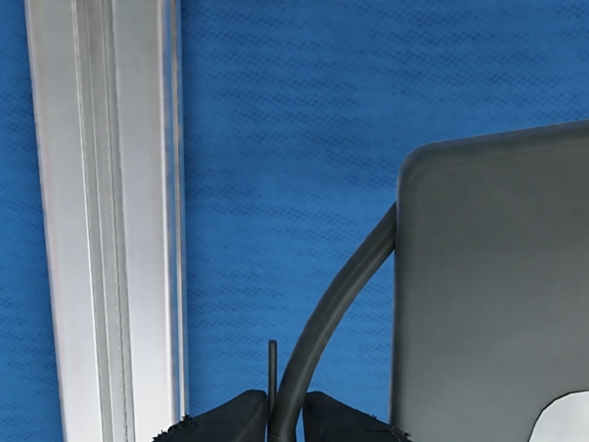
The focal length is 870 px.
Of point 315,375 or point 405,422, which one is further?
point 315,375

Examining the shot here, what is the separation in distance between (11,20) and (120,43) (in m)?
0.045

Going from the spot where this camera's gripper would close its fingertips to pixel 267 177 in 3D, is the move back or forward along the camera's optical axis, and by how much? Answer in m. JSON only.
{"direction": "forward", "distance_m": 0.072}

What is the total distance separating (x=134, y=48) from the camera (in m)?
0.187

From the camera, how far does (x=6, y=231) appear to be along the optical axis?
0.780 ft

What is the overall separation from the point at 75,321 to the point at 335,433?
0.102 m

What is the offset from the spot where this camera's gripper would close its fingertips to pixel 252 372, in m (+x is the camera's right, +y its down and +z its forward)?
(-0.010, 0.008, 0.095)

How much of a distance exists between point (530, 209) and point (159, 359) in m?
0.115

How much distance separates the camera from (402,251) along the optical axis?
0.451ft

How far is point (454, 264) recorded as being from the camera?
138 mm

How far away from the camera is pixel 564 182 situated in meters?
0.133

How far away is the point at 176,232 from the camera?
0.225 m

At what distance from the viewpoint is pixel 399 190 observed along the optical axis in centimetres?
13.5

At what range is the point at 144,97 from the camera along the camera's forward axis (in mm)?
192

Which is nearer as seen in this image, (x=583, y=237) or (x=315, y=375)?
(x=583, y=237)

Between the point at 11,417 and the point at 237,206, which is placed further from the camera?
the point at 11,417

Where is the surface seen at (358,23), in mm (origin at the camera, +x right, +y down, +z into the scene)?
(16, -49, 215)

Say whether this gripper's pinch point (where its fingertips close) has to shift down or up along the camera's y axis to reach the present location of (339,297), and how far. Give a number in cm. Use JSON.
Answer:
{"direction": "up", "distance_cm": 2.4}

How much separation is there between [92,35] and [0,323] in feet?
0.319

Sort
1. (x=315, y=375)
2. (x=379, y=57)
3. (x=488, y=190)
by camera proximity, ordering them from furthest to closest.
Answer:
(x=315, y=375)
(x=379, y=57)
(x=488, y=190)

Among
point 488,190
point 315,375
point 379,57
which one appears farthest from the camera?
point 315,375

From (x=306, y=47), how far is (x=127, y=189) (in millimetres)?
58

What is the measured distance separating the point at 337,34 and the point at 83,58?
0.205ft

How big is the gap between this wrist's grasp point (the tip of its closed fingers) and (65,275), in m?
0.077

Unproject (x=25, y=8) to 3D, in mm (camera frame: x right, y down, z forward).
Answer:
(-57, -45, 185)

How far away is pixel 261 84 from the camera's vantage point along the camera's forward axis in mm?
221

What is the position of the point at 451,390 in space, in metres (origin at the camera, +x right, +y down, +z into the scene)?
(0.026, 0.029, 0.147)
